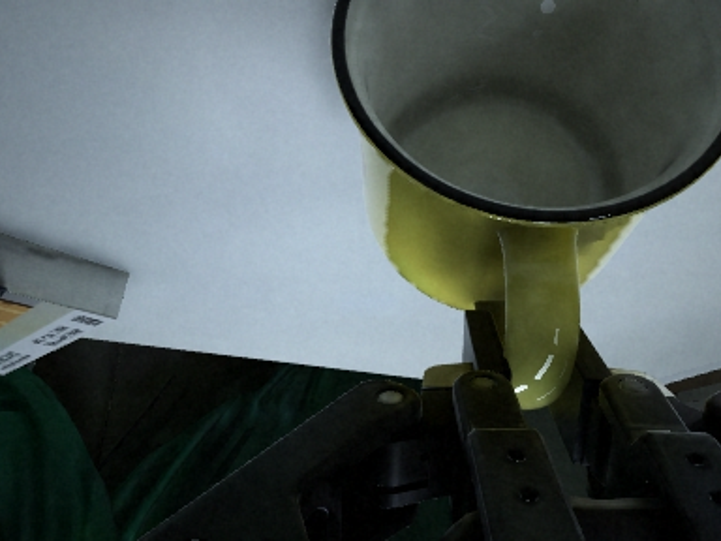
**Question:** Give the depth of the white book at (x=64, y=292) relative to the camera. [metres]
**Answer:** Looks like 0.385 metres.

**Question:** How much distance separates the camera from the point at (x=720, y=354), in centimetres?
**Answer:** Close to 52.9 centimetres.

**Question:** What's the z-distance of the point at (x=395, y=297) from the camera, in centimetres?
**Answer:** Roughly 43.7 centimetres.

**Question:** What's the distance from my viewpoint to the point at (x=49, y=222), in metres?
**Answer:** Close to 0.356 metres.

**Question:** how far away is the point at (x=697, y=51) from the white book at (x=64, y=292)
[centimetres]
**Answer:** Around 35.0 centimetres, point to point.

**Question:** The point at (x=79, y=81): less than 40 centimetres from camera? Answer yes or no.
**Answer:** Yes.

